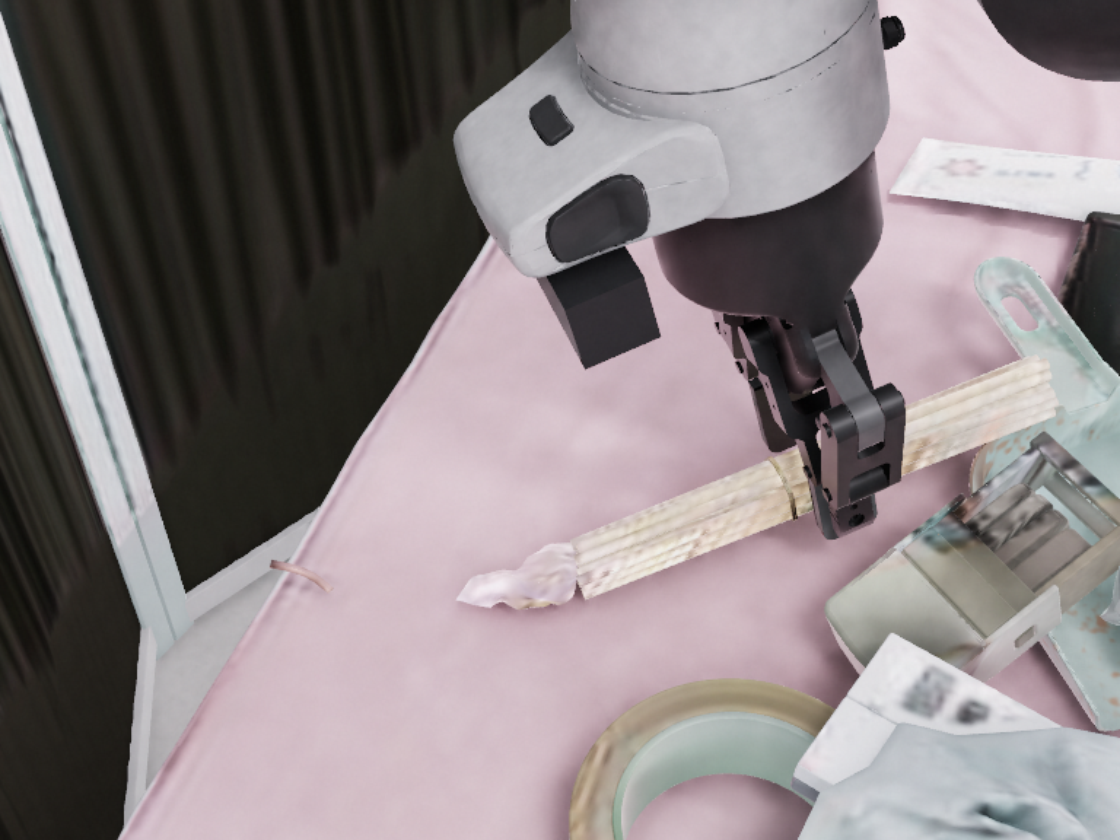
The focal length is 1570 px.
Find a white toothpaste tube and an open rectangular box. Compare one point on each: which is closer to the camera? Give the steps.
White toothpaste tube: pixel (1078, 180), depth ≈ 74.6 cm
Open rectangular box: pixel (1011, 568), depth ≈ 55.6 cm
Depths: 55.6 < 74.6
Closer: open rectangular box
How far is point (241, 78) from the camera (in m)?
1.207
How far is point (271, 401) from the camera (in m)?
1.427
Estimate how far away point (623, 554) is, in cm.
59.5
